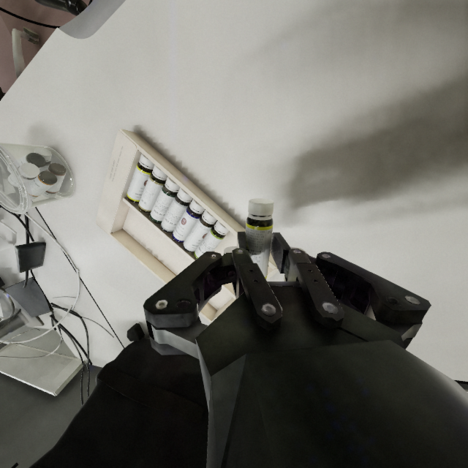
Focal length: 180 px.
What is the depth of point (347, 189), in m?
0.207
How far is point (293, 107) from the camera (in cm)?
19.6
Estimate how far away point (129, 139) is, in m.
0.247
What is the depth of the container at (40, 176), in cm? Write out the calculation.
Physical span ≈ 7.5 cm
Edge pixels: (21, 176), (62, 157)
Apparent span = √((62 − 21)² + (176 − 157)²) = 45 px
Distance = focal length × physical span ÷ apparent span = 180 × 7.5 ÷ 45 = 30.0 cm
